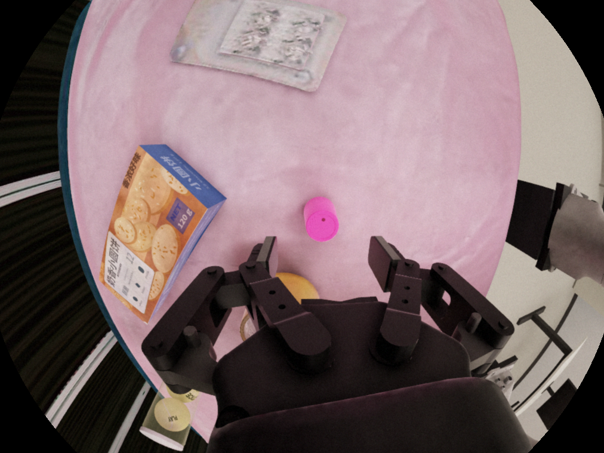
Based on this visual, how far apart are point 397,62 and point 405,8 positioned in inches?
3.37

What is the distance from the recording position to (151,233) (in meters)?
0.180

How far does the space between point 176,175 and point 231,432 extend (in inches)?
7.54

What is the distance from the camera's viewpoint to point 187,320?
0.067 m

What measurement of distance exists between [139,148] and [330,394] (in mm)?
220

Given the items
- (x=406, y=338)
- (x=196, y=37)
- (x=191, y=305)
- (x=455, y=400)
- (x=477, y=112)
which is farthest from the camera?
(x=477, y=112)

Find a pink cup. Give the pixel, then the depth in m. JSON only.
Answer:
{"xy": [323, 228], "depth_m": 0.178}

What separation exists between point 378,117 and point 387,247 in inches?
5.46

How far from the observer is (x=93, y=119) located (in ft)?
0.583

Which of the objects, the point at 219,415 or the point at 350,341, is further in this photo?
the point at 350,341

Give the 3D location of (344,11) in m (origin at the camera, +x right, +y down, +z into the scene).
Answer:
(0.044, -0.226, 0.149)

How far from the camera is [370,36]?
0.159m

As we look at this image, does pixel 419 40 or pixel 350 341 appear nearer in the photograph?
pixel 350 341

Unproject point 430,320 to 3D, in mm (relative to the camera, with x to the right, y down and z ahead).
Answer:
(194, 143, 276)

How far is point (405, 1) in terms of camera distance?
0.451 feet

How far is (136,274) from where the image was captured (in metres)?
0.196

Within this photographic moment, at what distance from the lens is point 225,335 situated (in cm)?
28.2

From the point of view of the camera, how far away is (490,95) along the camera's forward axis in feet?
0.557
